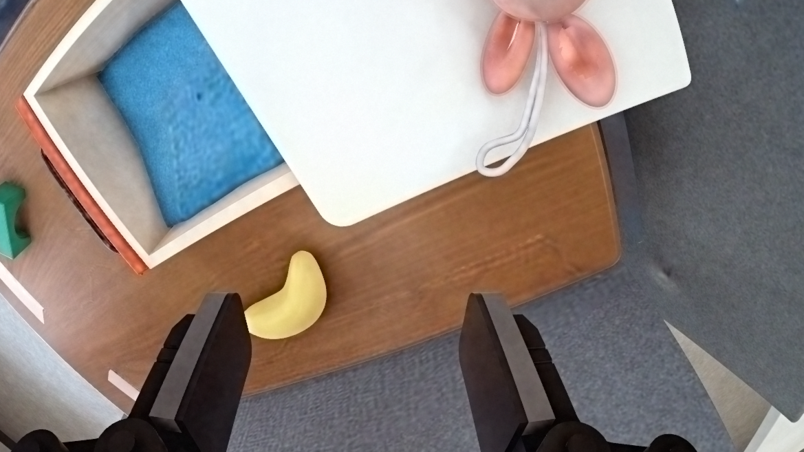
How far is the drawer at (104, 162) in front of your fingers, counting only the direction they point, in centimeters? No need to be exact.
approximately 10 cm

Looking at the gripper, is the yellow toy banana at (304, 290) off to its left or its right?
left

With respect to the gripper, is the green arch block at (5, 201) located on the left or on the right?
left

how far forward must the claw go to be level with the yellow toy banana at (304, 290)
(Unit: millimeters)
approximately 140 mm

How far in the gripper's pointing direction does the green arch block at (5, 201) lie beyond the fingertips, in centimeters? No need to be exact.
approximately 15 cm

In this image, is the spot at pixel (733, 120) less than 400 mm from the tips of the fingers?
yes

